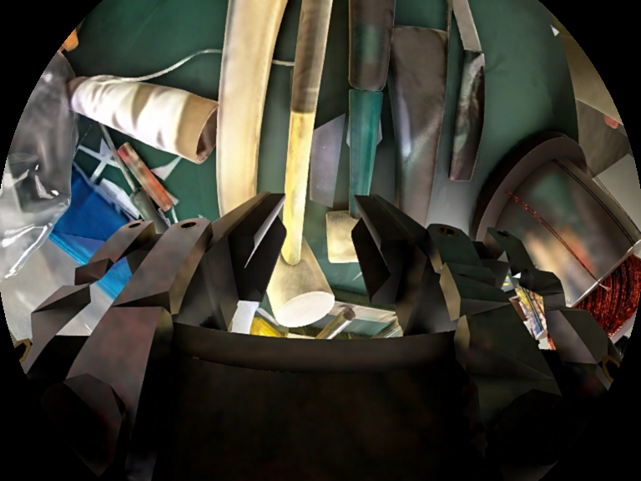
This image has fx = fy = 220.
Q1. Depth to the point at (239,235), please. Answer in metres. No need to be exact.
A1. 0.06 metres

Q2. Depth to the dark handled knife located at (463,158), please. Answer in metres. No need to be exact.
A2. 0.16 metres

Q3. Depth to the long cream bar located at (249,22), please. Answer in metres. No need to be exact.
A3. 0.08 metres

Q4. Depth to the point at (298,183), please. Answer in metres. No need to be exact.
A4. 0.14 metres

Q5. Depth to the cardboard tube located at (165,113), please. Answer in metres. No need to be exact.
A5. 0.10 metres

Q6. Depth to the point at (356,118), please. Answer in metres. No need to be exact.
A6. 0.13 metres

